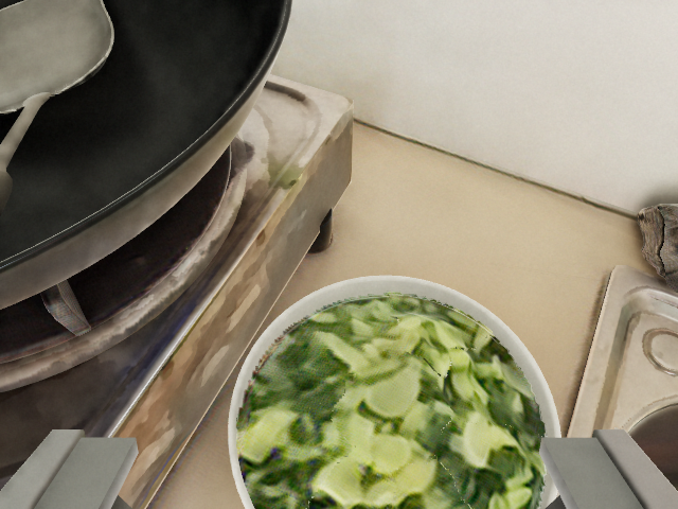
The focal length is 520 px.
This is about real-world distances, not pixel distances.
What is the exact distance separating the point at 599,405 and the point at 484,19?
0.873 feet

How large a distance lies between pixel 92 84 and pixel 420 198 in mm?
249

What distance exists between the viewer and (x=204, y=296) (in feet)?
0.829

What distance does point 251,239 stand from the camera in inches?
10.76

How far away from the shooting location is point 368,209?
0.422 metres

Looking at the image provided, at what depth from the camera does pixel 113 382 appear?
0.231 metres

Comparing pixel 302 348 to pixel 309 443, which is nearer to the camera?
pixel 309 443

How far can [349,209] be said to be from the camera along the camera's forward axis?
0.422 metres

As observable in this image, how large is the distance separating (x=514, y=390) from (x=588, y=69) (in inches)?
9.07

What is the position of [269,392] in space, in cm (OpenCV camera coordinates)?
(-3.3, 6.6, 25.1)

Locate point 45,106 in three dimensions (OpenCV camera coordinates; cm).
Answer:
(-16.9, -8.5, 30.2)

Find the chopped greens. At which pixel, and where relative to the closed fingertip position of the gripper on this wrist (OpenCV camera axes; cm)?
(409,396), offset (3.2, 3.1, 15.5)

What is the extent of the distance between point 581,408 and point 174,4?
34.9cm

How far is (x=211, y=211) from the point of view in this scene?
10.89 inches

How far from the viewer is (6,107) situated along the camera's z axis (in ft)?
0.930

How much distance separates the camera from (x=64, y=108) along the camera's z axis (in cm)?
30.0

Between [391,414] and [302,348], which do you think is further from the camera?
[302,348]

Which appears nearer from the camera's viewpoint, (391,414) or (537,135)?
(391,414)
